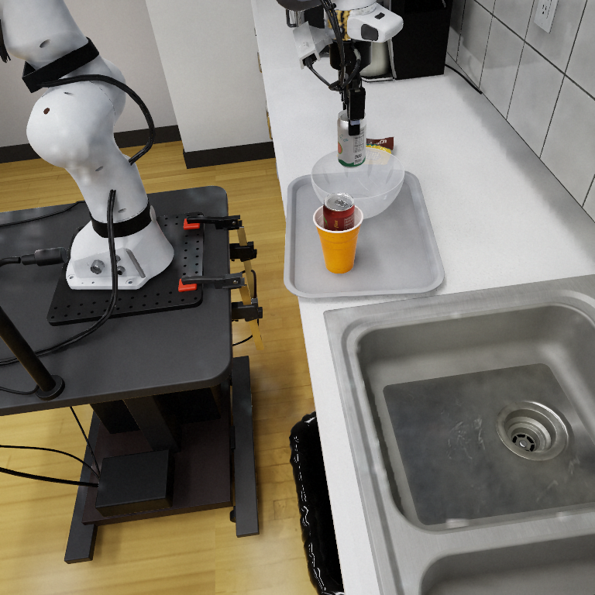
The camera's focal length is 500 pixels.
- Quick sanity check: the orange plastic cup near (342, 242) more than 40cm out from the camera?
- Yes.
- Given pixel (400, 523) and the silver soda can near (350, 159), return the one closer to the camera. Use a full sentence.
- Looking at pixel (400, 523) and the silver soda can near (350, 159), what sits nearer the lens is pixel (400, 523).
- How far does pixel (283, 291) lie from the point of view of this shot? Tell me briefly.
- Looking through the camera, pixel (283, 291) is about 216.7cm away.
